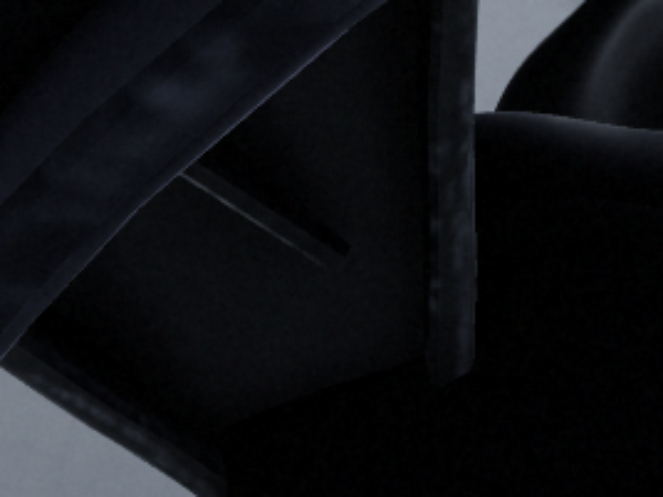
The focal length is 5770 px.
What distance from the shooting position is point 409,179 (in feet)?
1.555

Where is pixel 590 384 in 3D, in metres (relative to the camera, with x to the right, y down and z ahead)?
(0.021, 0.011, 0.479)

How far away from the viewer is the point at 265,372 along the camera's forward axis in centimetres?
48.2

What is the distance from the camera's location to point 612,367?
480 millimetres

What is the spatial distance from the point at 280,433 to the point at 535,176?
3.4cm

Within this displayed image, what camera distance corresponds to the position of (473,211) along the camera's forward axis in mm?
472

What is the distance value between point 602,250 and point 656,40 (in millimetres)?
150

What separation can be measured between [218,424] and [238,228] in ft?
0.062

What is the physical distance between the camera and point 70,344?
47.4 cm

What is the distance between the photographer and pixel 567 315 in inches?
18.95

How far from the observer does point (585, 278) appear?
48.3cm

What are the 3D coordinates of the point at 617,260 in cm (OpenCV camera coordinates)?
(2.4, 0.1, 48.4)

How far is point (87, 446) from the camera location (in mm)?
647

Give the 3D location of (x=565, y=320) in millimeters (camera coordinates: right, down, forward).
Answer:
(20, 6, 481)

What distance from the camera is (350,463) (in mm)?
481
